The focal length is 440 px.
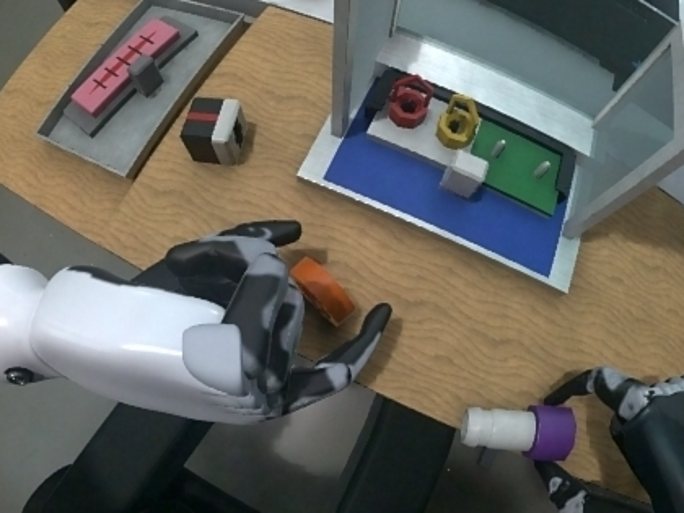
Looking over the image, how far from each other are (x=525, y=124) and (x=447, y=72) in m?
0.07

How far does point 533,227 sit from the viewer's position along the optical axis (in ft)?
0.94

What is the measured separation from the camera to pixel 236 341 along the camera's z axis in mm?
130

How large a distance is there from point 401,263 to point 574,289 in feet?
0.42

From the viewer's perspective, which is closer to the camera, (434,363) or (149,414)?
(434,363)

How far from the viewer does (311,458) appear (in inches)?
36.38

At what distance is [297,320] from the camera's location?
0.16 m

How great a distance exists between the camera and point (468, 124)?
0.930ft

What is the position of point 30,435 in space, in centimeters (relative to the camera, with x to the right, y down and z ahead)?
(-82.8, 46.1, 89.8)

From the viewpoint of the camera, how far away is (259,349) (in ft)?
0.43

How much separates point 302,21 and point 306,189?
164 mm

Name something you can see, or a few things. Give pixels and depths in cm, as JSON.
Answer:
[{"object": "yellow ring", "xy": [469, 134], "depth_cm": 27.2}, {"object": "metal tray", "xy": [144, 119], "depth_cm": 34.7}, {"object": "hollow tube", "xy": [521, 430], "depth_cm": 23.2}, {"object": "house-shaped box", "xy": [508, 36], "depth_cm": 26.5}]

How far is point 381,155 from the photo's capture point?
296 mm

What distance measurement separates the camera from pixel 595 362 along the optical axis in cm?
27.2

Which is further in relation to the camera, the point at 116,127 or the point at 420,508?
the point at 420,508

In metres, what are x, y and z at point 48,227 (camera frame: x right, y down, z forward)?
(-0.828, -0.091, 1.058)

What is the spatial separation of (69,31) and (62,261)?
83.1cm

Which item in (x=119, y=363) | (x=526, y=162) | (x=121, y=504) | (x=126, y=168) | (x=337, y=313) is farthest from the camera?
(x=121, y=504)
